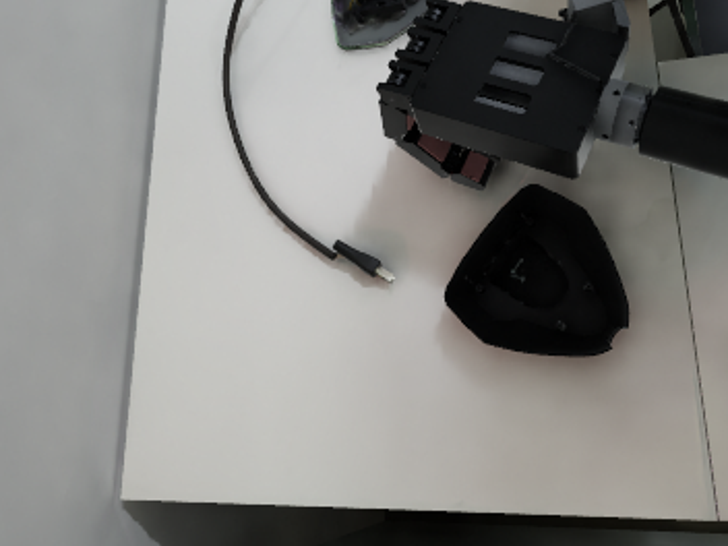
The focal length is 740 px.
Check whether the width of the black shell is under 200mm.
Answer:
yep
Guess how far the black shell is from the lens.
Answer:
about 601mm
